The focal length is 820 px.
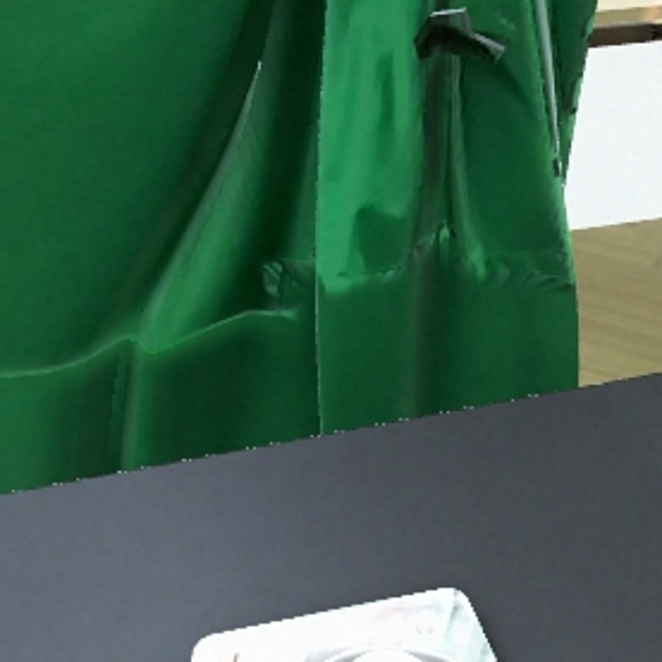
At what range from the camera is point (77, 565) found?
16.76 inches

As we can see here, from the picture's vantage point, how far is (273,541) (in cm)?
42.8

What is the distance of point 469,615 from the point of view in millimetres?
354

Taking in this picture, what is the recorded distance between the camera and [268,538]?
1.410 ft

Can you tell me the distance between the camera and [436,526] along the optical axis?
0.427m

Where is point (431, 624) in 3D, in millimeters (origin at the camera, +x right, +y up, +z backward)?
(44, -131, -350)

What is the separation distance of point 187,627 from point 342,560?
8.3 centimetres

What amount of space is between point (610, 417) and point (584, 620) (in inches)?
6.21

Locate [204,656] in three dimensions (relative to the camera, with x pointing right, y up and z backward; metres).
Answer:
(-0.055, -0.142, -0.348)

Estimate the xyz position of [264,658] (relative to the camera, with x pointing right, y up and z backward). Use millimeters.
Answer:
(-29, -142, -345)

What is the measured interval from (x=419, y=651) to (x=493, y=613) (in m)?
0.234

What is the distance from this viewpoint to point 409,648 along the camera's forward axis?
6.42 inches

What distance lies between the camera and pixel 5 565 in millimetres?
430

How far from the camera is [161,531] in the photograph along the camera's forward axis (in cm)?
44.1

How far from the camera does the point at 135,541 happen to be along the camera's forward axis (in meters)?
0.436
